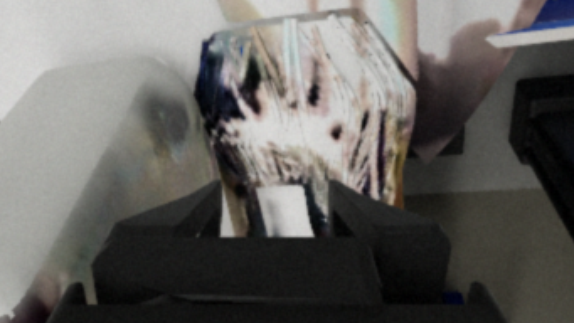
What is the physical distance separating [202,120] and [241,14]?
0.082 meters

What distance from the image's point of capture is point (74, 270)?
19.8cm

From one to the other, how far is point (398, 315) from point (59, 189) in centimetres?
16.9

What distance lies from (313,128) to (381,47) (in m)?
0.069

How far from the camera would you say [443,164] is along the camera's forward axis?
1047 mm

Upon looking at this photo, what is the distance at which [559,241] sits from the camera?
1428 millimetres

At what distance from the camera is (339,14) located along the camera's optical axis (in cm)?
27.9

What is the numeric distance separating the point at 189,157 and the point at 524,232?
4.536ft

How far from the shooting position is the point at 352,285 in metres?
0.106

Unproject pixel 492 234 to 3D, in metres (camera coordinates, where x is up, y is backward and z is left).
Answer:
(-0.217, -1.434, -0.626)

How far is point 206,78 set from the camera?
1.005ft

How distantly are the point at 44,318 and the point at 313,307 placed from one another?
13.3 centimetres

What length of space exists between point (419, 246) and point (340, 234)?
62 mm

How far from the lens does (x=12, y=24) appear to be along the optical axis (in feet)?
0.986

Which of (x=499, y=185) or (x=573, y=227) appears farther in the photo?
(x=499, y=185)

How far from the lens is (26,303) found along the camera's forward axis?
0.178m

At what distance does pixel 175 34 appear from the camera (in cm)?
29.6

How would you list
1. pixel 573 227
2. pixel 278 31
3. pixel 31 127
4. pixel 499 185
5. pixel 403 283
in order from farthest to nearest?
1. pixel 499 185
2. pixel 573 227
3. pixel 278 31
4. pixel 31 127
5. pixel 403 283

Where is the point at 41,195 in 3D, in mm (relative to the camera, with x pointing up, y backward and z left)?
(-15, -204, 111)

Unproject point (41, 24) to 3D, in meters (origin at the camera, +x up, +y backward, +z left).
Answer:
(0.095, -0.299, 0.170)

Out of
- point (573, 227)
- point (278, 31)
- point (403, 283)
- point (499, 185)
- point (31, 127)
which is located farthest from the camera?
point (499, 185)
